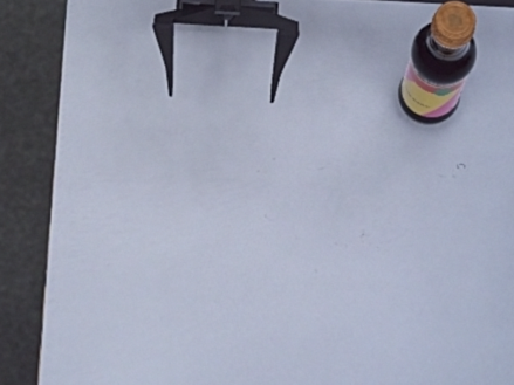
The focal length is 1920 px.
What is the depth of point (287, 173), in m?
2.040
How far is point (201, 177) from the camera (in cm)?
204.0
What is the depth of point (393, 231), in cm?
201.9
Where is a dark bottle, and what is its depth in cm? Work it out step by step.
Position in the image: (423, 86)
Endpoints: (411, 53), (469, 72)
Size in the image = √((469 - 411)² + (72 - 53)²) = 61 px
Real size ≈ 6.1 cm
Distance = focal length × real size / size in the image = 1920 × 6.1 / 61 = 192.0 cm
